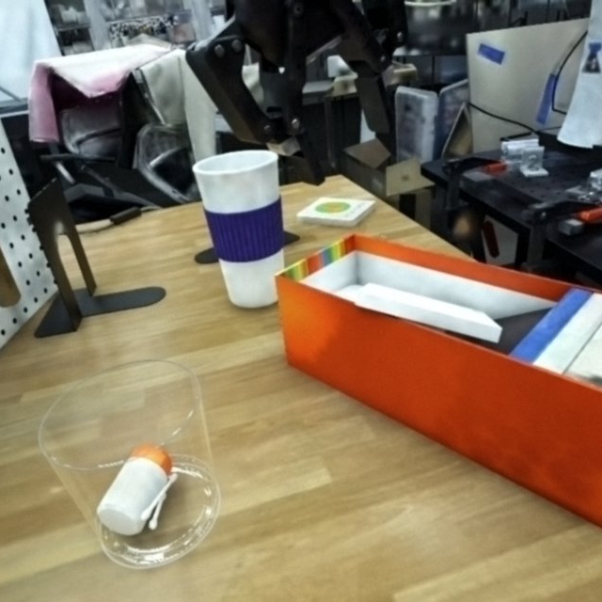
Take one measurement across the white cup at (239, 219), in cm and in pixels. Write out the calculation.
True span ≈ 17.4 cm
Opposite edges: (234, 152), (246, 307)
Span in pixels = sqrt((246 - 234)^2 + (307 - 152)^2) = 155 px
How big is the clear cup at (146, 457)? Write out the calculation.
True span ≈ 12.4 cm
Opposite edges: (94, 374), (199, 543)
Span in pixels = sqrt((199 - 94)^2 + (543 - 374)^2) = 199 px
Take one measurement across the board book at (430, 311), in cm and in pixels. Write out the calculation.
True span ≈ 9.5 cm
Opposite edges: (357, 292), (501, 330)
Span in pixels = sqrt((501 - 357)^2 + (330 - 292)^2) = 149 px
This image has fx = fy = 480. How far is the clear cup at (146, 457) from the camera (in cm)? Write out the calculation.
Depth = focal length * true span / span in pixels = 480 * 12.4 / 199 = 29.9 cm
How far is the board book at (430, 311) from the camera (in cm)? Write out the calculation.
Depth = focal length * true span / span in pixels = 480 * 9.5 / 149 = 30.6 cm
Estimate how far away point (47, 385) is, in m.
0.47
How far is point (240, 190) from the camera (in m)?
0.47
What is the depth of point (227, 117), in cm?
27.6
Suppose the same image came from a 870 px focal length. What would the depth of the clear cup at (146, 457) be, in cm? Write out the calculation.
Depth = focal length * true span / span in pixels = 870 * 12.4 / 199 = 54.2 cm
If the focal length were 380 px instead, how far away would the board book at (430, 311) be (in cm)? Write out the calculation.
Depth = focal length * true span / span in pixels = 380 * 9.5 / 149 = 24.2 cm
